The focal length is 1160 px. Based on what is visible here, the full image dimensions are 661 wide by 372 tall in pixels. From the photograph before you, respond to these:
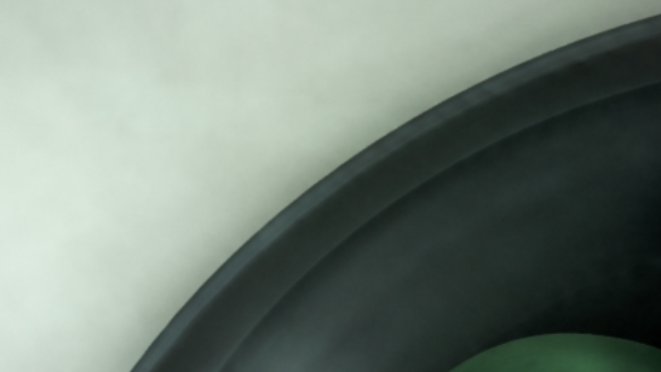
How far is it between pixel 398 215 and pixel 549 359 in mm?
34

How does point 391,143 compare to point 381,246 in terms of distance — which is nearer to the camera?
point 391,143

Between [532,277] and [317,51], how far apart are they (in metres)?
0.049

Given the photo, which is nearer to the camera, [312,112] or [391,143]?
[391,143]

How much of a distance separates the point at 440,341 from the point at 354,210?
3.4cm

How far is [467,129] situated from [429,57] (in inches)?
1.30

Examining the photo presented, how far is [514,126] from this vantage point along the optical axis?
16.0cm

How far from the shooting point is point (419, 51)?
0.594 ft

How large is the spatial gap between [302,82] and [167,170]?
26 millimetres

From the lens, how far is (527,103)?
0.496 ft

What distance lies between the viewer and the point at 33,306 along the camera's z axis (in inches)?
7.52

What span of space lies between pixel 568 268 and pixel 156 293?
0.066m

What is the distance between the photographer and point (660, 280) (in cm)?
17.7

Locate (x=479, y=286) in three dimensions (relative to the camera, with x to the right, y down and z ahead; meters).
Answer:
(0.023, 0.016, 0.178)

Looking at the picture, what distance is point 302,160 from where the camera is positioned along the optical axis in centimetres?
18.5

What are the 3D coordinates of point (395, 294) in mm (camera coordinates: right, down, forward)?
(10, 17, 179)

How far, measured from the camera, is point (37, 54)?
0.603ft

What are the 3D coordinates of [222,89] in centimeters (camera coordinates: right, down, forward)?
(-1.7, -1.5, 18.3)

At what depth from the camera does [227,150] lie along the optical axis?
0.185 meters

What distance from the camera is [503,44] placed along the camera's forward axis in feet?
0.591
